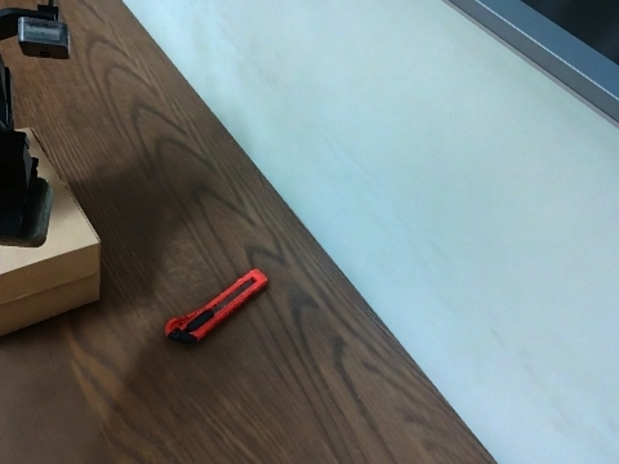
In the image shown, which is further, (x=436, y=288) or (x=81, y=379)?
(x=436, y=288)

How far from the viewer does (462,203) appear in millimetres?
556

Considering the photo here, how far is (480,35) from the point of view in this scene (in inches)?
19.23

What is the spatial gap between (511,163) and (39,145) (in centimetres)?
50.5

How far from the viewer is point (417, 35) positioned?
54.2cm

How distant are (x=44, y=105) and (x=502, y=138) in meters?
0.662

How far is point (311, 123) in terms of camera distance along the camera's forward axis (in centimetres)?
71.4

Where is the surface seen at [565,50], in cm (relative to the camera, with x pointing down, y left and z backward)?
(-14.4, -20.3, -44.3)

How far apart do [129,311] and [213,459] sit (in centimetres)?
19.3

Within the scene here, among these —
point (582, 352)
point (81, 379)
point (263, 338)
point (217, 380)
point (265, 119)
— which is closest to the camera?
point (582, 352)

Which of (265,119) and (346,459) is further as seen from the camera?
(265,119)

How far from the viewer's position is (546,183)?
1.571ft

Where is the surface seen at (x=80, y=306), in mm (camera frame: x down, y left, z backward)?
(83, 256, -613)

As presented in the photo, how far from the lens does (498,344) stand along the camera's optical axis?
57.1 centimetres

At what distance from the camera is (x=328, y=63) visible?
25.83 inches

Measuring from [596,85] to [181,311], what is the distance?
473mm

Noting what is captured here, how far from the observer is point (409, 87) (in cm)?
56.8

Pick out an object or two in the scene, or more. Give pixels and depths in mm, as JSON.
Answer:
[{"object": "red box cutter", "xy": [240, 293], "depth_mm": 673}]
